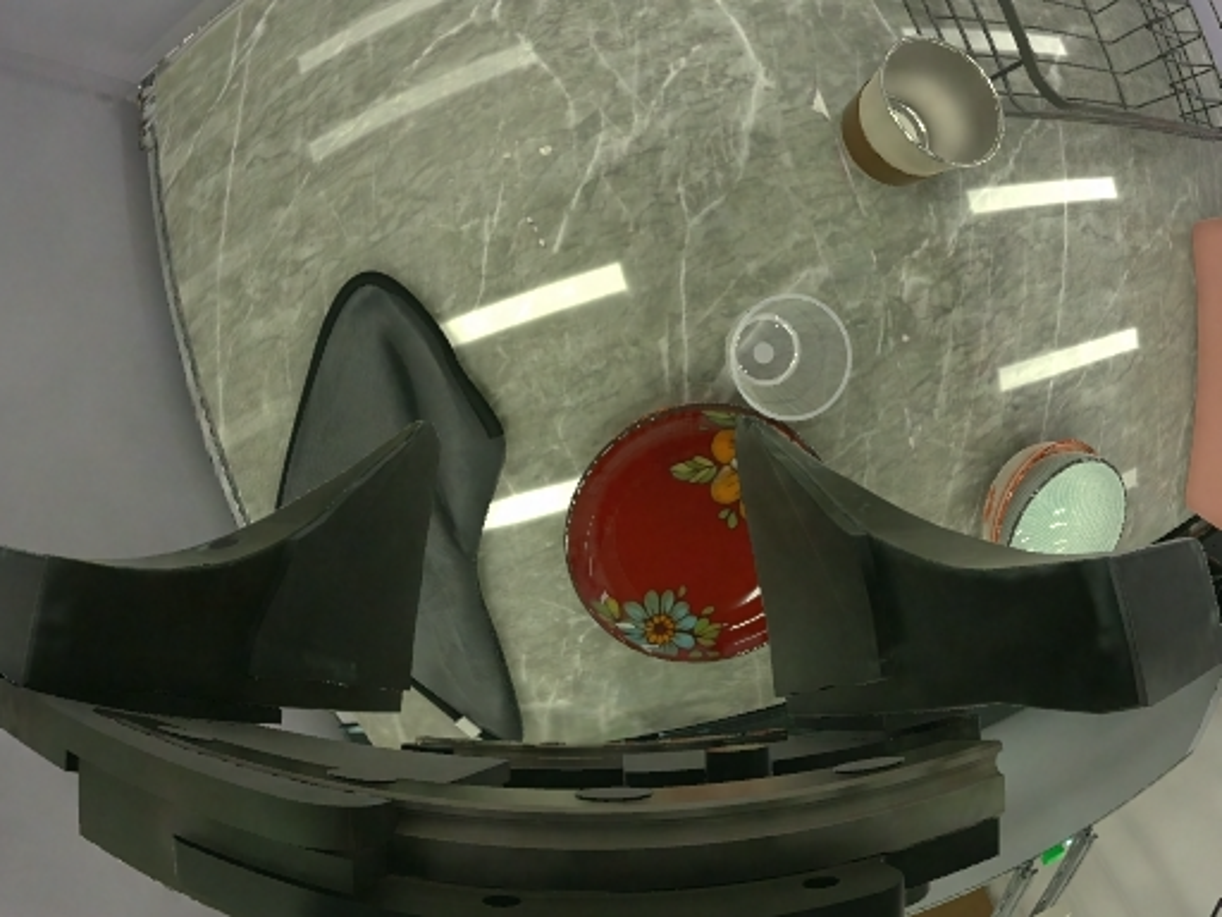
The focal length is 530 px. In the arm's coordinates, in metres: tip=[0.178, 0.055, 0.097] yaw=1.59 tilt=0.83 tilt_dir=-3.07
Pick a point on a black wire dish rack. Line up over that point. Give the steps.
Black wire dish rack: at (1077, 108)
Spot straight below the gripper: (617, 356)
Gap right in the image ≈ 0.251 m
Gap up in the image ≈ 0.150 m
Image right, in the arm's axes = (cos(yaw), sin(yaw)) = (cos(1.59), sin(1.59)) = (-0.019, 1.000)
Image up, in the arm's axes = (-sin(yaw), cos(yaw)) = (-1.000, -0.019)
Move = gap right * image right + gap up * image up = 0.251 * (-0.019, 1.000) + 0.150 * (-1.000, -0.019) = (-0.155, 0.248) m
Goal = tip + move = (0.178, 0.055) + (-0.155, 0.248) = (0.023, 0.303) m
Length of the move = sqrt((-0.155)^2 + 0.248^2) = 0.292 m
Lined up before moving (within 0.02 m)? 0.292 >= 0.02, so no
